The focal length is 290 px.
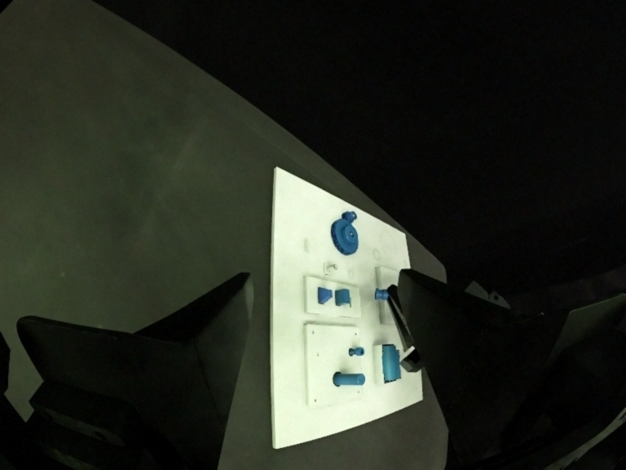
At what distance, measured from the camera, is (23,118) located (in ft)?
0.595

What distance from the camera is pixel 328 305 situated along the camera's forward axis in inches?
15.92

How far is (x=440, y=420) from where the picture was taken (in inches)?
22.37

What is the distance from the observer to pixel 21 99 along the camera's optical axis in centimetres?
18.0

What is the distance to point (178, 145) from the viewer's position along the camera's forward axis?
0.325m

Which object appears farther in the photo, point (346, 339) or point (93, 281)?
point (346, 339)

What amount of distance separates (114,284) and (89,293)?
27mm

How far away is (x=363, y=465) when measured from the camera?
0.361 meters

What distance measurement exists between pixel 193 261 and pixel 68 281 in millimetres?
137

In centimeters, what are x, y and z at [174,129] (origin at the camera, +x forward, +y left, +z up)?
(32.6, 17.5, 13.4)

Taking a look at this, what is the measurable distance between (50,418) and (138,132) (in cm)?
33.7

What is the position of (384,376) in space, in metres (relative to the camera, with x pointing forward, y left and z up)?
(0.424, -0.115, -0.228)

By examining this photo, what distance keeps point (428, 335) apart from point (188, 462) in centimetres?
7.6

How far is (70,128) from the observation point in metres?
0.225

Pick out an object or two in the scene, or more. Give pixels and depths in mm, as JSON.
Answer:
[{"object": "large blue round gear", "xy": [339, 230], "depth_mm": 475}, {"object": "large blue cylinder", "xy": [392, 357], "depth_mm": 436}]

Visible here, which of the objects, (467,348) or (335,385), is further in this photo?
(335,385)

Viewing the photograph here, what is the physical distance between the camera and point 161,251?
10.81 inches

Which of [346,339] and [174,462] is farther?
[346,339]
